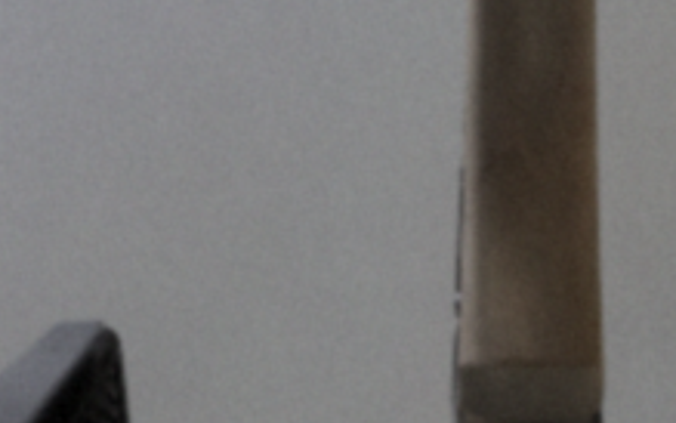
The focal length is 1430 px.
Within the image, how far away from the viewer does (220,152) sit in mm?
590

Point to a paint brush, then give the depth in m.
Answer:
(520, 189), 0.110 m

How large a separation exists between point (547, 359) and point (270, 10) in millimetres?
529

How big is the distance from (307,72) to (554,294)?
1.654ft

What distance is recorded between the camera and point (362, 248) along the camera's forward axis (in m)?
0.565

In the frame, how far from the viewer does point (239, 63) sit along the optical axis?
0.610m

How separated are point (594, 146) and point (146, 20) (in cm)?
52.9

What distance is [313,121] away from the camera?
1.947 feet

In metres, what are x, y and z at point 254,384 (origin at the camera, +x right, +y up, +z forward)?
(-0.031, -0.064, 0.542)

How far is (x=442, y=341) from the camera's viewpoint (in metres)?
0.544

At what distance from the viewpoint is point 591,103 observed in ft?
0.366

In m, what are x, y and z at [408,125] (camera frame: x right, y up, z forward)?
(0.029, 0.036, 0.589)

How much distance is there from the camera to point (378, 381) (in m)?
0.539

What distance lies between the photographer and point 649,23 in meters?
0.603
